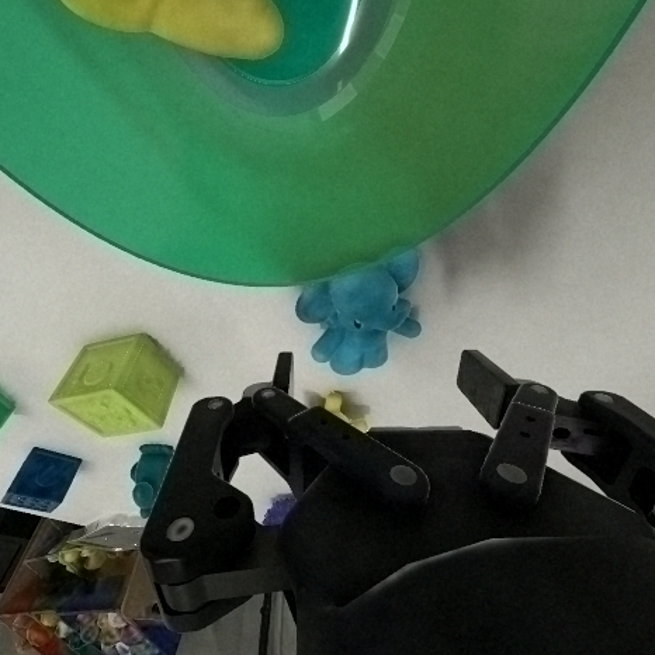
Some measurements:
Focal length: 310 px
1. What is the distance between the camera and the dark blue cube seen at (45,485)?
336 mm
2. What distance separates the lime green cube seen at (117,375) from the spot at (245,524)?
183 mm
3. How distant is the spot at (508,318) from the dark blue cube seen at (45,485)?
510 mm
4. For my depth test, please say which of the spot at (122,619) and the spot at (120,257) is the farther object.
the spot at (122,619)
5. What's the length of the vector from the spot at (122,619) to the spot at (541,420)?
1389 mm
